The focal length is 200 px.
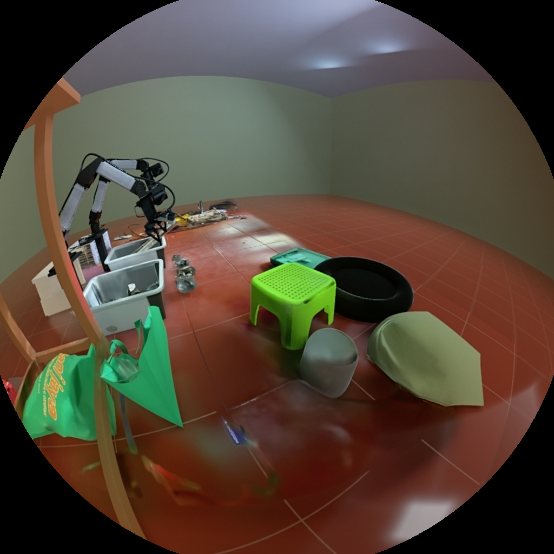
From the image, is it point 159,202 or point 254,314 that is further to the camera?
point 159,202

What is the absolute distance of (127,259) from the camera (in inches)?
34.35

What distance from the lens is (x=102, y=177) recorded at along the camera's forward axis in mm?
748

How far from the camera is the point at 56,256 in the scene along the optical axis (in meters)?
0.26

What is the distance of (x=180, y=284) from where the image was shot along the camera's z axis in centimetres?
76.7

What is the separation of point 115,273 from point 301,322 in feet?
2.67

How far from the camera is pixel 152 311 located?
416 mm

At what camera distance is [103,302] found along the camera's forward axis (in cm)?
66.9

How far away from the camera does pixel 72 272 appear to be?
12.40 inches

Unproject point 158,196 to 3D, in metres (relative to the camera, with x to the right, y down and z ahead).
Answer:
(-0.499, -0.338, 0.704)

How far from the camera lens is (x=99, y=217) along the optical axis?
2.886 feet

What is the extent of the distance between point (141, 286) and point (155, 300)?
10.99 inches

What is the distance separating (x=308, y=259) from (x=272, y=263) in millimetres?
193

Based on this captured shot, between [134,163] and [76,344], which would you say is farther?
[134,163]

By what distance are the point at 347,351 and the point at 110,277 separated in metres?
0.96

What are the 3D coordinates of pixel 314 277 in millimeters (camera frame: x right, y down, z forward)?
(117, 3, 621)

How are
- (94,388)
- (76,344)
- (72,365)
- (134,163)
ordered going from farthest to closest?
(134,163) → (76,344) → (72,365) → (94,388)
